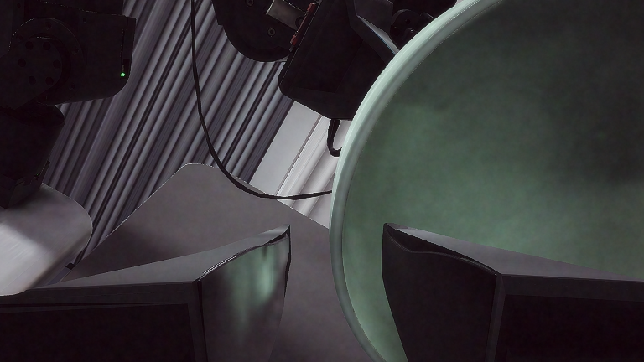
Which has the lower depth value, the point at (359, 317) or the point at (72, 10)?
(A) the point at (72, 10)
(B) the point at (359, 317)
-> B
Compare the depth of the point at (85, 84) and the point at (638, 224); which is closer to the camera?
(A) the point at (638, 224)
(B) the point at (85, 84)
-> A
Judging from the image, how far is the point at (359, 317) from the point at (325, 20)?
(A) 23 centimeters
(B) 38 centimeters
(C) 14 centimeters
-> C
